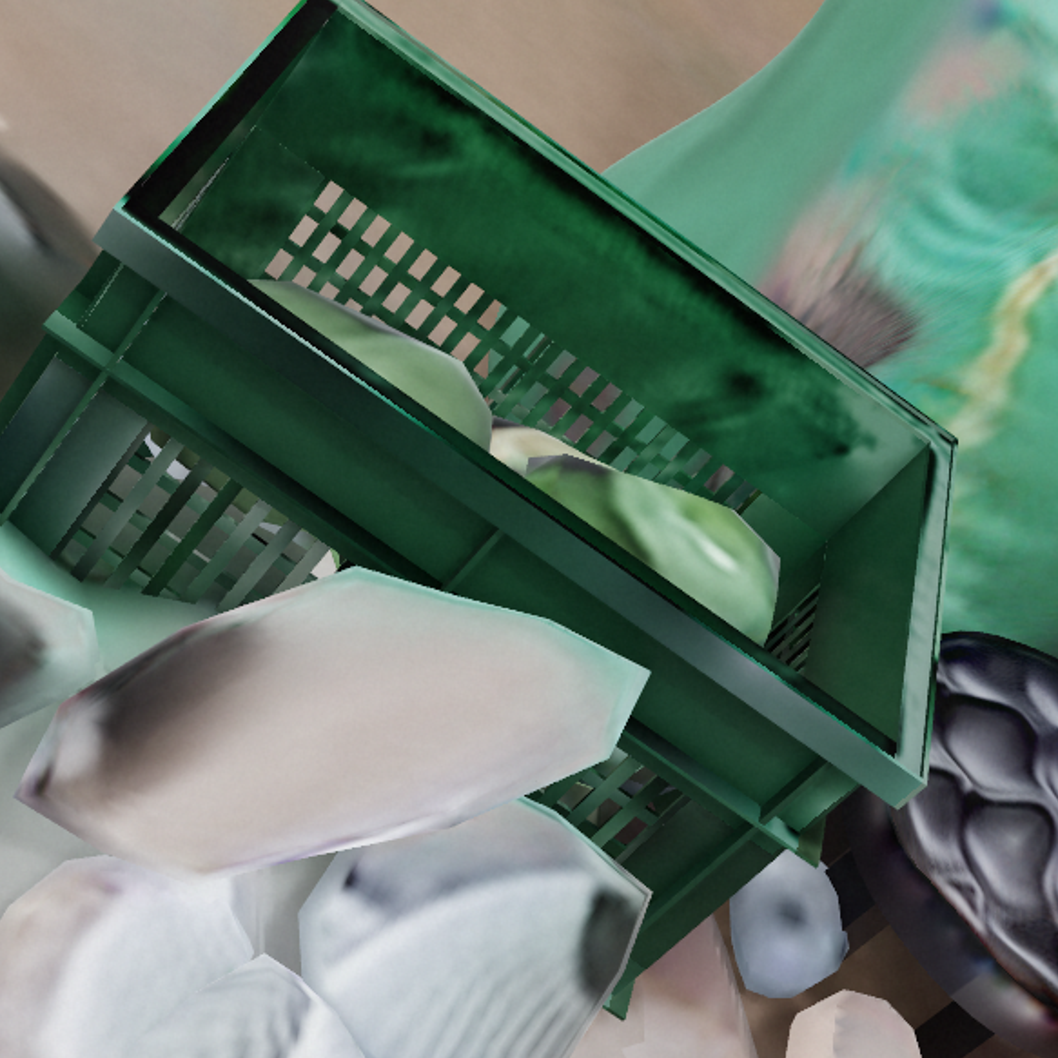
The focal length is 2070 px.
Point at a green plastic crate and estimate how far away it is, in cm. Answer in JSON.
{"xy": [775, 409], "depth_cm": 143.3}
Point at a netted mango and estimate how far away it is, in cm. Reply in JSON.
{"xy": [11, 1031], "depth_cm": 101.2}
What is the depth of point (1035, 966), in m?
1.294
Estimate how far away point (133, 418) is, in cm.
115.0
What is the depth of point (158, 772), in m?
1.063
